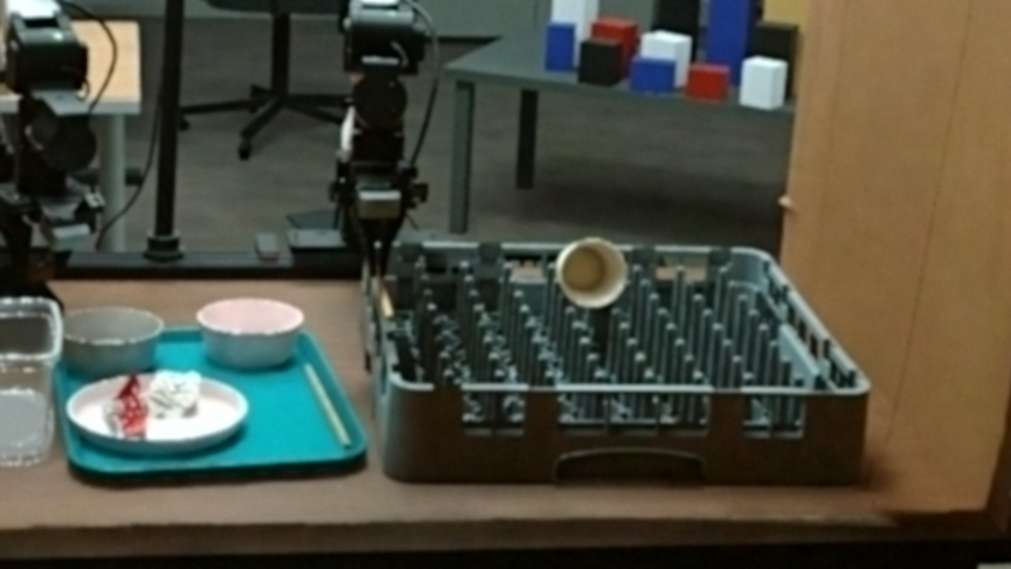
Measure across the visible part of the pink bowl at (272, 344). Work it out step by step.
Physical size ≈ 10.9 cm
Opposite edges: (201, 334), (298, 334)
Size in the image = 298 − 201 = 97 px
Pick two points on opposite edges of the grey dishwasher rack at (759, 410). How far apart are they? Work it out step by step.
Physical size ≈ 51.8 cm
Opposite edges: (365, 363), (855, 366)
Size in the image = √((855 − 365)² + (366 − 363)²) = 490 px
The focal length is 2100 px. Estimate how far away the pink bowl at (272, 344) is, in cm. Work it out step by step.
Depth = focal length × physical size / size in the image = 2100 × 10.9 / 97 = 236.0 cm
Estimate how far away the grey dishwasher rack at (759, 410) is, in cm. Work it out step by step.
Depth = focal length × physical size / size in the image = 2100 × 51.8 / 490 = 222.0 cm
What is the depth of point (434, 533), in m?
2.00
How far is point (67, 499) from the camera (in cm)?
203.7
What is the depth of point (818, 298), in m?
2.66
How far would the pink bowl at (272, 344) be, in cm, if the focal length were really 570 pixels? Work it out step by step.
Depth = focal length × physical size / size in the image = 570 × 10.9 / 97 = 64.1 cm
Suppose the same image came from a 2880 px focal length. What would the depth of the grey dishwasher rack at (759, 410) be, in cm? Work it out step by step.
Depth = focal length × physical size / size in the image = 2880 × 51.8 / 490 = 304.5 cm
